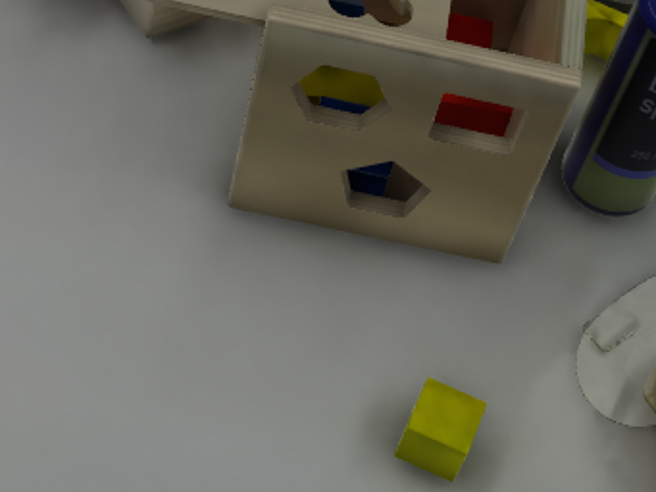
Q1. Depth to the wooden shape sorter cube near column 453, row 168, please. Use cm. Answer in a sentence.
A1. The depth of the wooden shape sorter cube near column 453, row 168 is 86.5 cm.

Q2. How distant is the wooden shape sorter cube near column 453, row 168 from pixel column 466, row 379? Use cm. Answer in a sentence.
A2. The vector from pixel column 466, row 379 to the wooden shape sorter cube near column 453, row 168 has a length of 10.2 cm.

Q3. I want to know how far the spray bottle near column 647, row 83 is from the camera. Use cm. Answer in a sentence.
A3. The distance between the lens and the spray bottle near column 647, row 83 is 86.6 cm.

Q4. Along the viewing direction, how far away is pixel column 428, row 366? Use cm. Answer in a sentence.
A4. The depth of pixel column 428, row 366 is 88.2 cm.

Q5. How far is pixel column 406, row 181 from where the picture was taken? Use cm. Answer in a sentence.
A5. Pixel column 406, row 181 has a depth from the camera of 92.5 cm.

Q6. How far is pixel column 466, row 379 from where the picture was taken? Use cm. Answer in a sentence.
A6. As far as I can tell, pixel column 466, row 379 is 88.2 cm from the camera.

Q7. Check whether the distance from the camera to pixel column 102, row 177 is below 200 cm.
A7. yes

